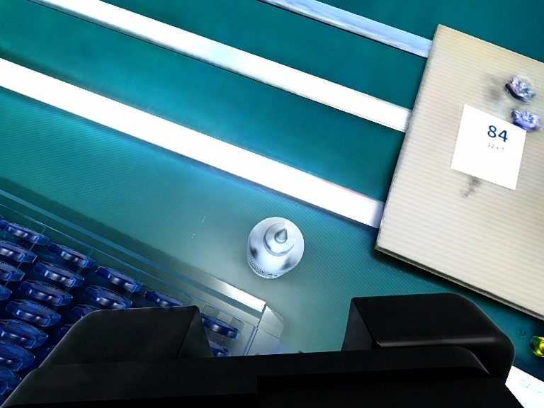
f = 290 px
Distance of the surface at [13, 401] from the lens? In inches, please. 1.3 in
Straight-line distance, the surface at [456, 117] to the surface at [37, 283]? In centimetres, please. 57.3 cm
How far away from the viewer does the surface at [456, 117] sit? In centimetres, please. 42.7 cm
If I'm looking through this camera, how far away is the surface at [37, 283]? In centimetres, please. 30.5 cm
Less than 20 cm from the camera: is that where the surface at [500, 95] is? no
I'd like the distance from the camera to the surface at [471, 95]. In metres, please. 0.442 m
